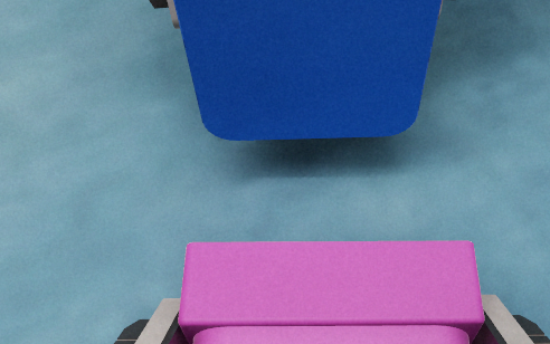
**Which has the larger distance to the camera, the spot at pixel (230, 93) or the pink toy block @ (383, 305)? Answer in a sentence.**
Between the spot at pixel (230, 93) and the pink toy block @ (383, 305), the one lying at greater depth is the spot at pixel (230, 93).

**Now find how far the pink toy block @ (383, 305) is from the spot at pixel (441, 93). In inches, please. Answer in a sentence.**
A string stretched from the spot at pixel (441, 93) to the pink toy block @ (383, 305) would measure 4.5 inches.

**What depth would a depth sensor at the camera report for the spot at pixel (253, 264)? In inches, please. Answer in a sentence.**
The distance from the camera to the spot at pixel (253, 264) comes out to 5.2 inches.

**Along the viewing direction, how far away is the spot at pixel (441, 93)? In inches, please. Answer in a sentence.**
The range from the camera to the spot at pixel (441, 93) is 8.6 inches.

